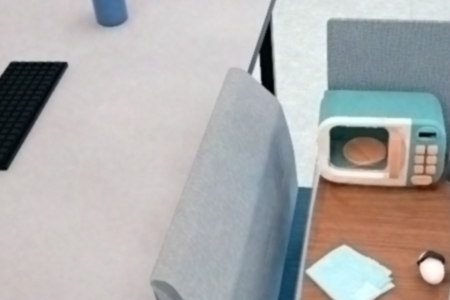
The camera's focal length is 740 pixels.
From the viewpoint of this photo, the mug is 1.8 m away.
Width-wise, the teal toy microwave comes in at 0.2 m.
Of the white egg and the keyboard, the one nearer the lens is the white egg.
